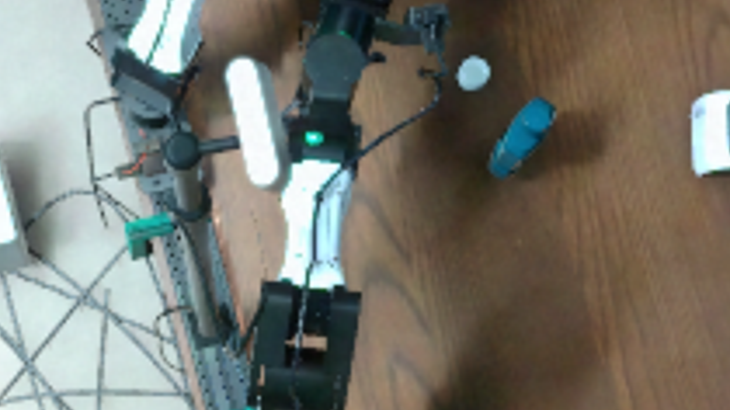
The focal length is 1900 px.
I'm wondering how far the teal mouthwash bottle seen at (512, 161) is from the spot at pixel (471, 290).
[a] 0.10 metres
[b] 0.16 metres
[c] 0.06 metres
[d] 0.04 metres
b
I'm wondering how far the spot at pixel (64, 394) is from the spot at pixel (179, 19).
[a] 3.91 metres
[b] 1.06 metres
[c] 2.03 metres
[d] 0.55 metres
b
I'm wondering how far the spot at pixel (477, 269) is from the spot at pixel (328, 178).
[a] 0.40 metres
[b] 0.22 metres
a
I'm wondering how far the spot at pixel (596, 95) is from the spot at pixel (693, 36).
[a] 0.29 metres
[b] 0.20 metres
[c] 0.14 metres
c
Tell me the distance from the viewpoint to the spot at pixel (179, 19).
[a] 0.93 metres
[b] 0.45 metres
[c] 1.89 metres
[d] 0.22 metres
c
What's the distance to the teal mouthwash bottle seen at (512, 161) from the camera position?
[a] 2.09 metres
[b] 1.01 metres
a
